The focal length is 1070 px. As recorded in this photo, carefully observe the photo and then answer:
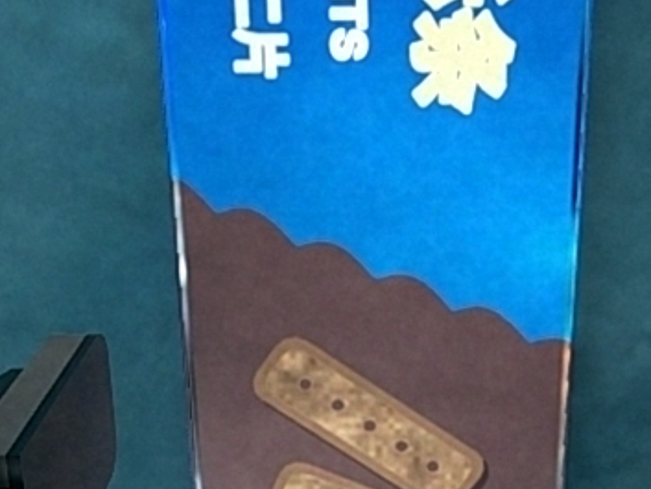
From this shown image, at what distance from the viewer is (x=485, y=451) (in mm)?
150

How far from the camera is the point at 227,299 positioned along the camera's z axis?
0.144m

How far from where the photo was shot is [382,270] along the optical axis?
142 mm

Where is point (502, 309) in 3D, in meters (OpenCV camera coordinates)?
(0.024, 0.009, 0.143)

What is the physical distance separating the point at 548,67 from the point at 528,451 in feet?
0.176

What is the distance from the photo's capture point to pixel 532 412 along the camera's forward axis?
14.7 centimetres

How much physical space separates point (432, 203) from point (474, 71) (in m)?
0.018

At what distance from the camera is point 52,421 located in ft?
0.408

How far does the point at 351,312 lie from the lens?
0.144 meters

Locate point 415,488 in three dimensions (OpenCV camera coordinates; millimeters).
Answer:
(13, 35, 152)

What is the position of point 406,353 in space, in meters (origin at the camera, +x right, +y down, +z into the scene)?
(0.011, 0.015, 0.146)

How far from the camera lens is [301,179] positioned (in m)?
0.139

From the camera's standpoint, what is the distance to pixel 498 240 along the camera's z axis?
14.0 cm

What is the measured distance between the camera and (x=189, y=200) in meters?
0.140
